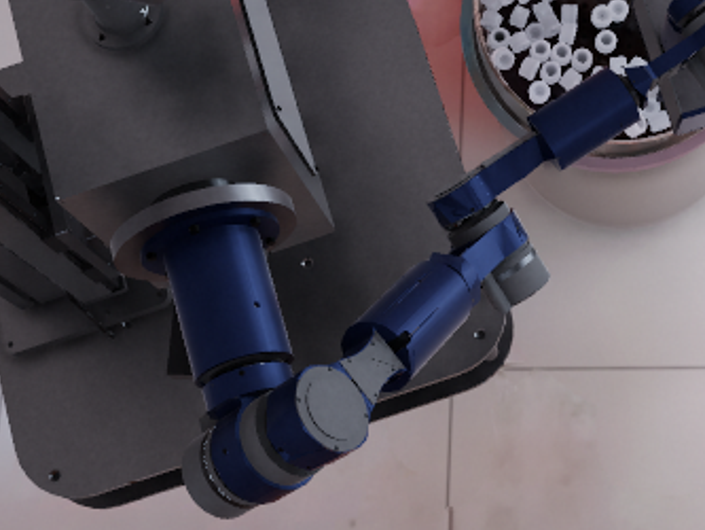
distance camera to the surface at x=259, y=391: 1.24 m.
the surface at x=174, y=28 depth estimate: 1.28 m.
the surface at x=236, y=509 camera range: 1.26 m.
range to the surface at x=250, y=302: 1.26 m.
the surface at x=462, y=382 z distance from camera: 1.71 m.
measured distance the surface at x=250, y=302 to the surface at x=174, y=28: 0.23 m.
